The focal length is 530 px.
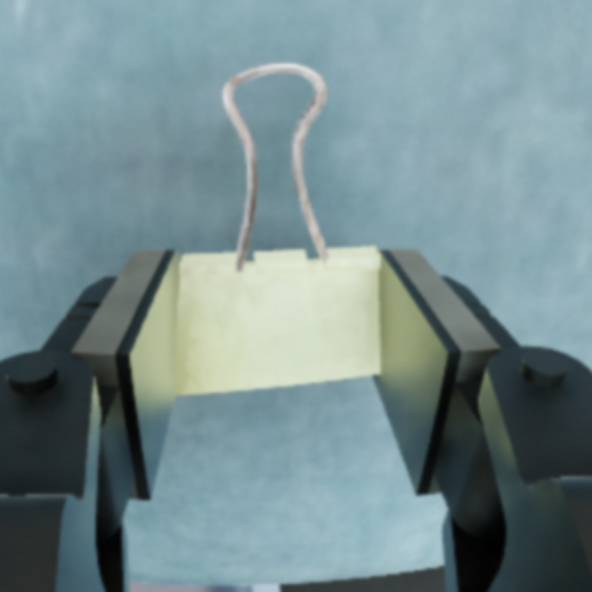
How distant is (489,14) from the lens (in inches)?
4.93

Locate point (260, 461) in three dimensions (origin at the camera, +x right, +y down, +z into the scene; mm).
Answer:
(-12, 60, 183)

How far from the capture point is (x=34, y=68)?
0.399 ft

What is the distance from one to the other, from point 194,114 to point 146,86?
0.015 meters

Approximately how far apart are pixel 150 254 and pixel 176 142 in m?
0.065

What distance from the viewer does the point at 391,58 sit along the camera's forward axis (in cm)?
12.9

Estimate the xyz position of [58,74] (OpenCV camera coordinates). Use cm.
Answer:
(-6.4, -5.9, 12.3)

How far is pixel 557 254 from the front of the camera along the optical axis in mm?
158

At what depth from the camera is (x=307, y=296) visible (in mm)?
86

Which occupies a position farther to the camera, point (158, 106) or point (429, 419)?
point (158, 106)

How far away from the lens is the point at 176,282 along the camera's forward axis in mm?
84

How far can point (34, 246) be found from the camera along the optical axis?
0.143 m

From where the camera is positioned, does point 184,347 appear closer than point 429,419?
No

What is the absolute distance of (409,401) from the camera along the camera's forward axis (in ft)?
0.227

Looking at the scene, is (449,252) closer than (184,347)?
No

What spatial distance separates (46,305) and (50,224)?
0.027 meters

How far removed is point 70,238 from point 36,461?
12.1 cm
